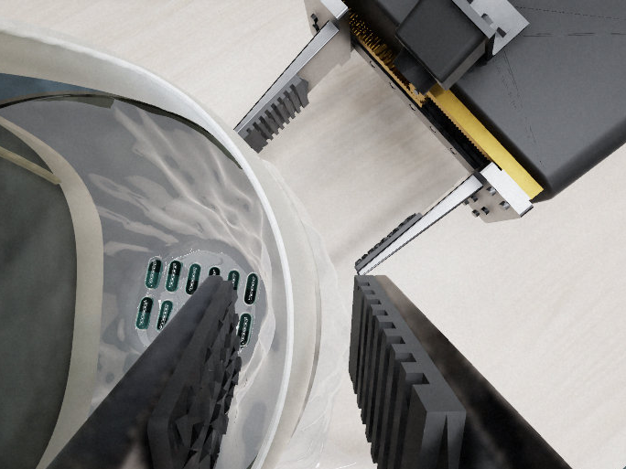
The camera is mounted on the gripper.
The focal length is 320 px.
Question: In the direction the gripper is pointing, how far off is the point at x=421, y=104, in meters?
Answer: Roughly 0.097 m.

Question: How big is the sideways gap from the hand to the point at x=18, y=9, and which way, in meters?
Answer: Maybe 0.202 m left.

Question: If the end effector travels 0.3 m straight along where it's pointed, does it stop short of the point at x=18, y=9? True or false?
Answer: false

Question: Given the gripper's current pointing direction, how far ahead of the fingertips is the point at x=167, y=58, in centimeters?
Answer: 21.8 cm.

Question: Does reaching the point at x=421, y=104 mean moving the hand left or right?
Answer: That's right.

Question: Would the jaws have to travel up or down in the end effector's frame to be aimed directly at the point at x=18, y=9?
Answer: Go up.

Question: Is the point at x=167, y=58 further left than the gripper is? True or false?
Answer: true

